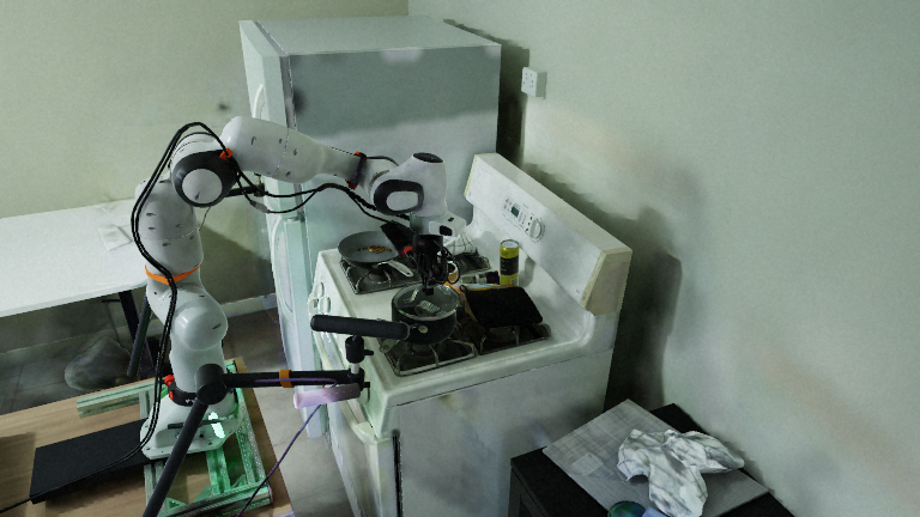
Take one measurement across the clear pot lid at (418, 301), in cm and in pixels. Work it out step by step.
Real size ~ 16.6 cm
Edge pixels: (394, 301), (461, 301)
Apparent size = 461 - 394 = 67 px
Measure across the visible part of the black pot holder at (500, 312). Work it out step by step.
Real size ~ 18.1 cm
Edge pixels: (469, 306), (536, 307)
Apparent size = sqrt((536 - 469)**2 + (307 - 306)**2) = 67 px
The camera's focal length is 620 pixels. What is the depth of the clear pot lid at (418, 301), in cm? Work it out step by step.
Distance from the camera = focal length * real size / apparent size = 620 * 16.6 / 67 = 153.6 cm
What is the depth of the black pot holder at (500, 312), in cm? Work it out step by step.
Distance from the camera = focal length * real size / apparent size = 620 * 18.1 / 67 = 167.5 cm
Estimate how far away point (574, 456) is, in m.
1.497
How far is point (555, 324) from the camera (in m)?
1.706
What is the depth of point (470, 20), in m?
2.416
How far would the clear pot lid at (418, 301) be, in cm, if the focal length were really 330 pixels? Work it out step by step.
Distance from the camera = focal length * real size / apparent size = 330 * 16.6 / 67 = 81.8 cm
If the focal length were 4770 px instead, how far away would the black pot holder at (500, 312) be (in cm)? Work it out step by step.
Distance from the camera = focal length * real size / apparent size = 4770 * 18.1 / 67 = 1288.6 cm
